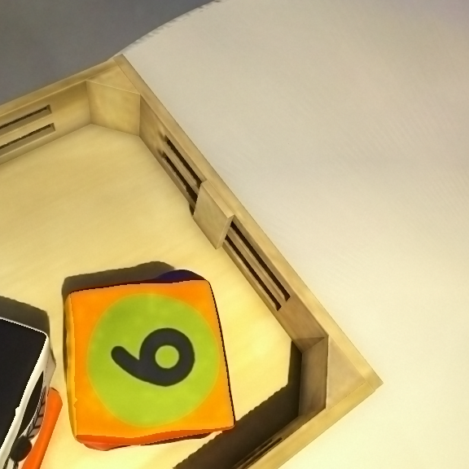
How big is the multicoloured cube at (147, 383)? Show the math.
Physical size ≈ 7.7 cm
Edge pixels: (133, 281), (156, 444)
Size in the image = √((156 - 133)² + (444 - 281)²) = 165 px
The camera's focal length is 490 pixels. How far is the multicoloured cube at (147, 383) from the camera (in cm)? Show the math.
Distance from the camera = focal length × physical size / size in the image = 490 × 7.7 / 165 = 22.9 cm
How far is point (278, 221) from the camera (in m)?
0.369
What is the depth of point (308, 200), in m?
0.379
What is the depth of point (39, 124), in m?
0.358
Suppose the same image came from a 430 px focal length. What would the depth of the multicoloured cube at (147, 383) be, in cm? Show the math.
Distance from the camera = focal length × physical size / size in the image = 430 × 7.7 / 165 = 20.1 cm
